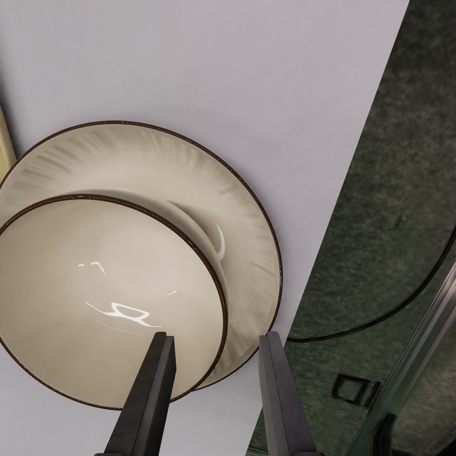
I want to know the distance between the gripper fingertips and the surface at (181, 257). Use m. Digits only. 0.07
What 3D move, in the hand's own frame, puts the fingertips on the surface at (12, 245) (m)? Digits only. Count left and up and forward as positive. 0.10, 0.03, 0.03
Along the approach direction, how far must the gripper still advance to reach the surface at (70, 310) (m)? Digits only. 0.06
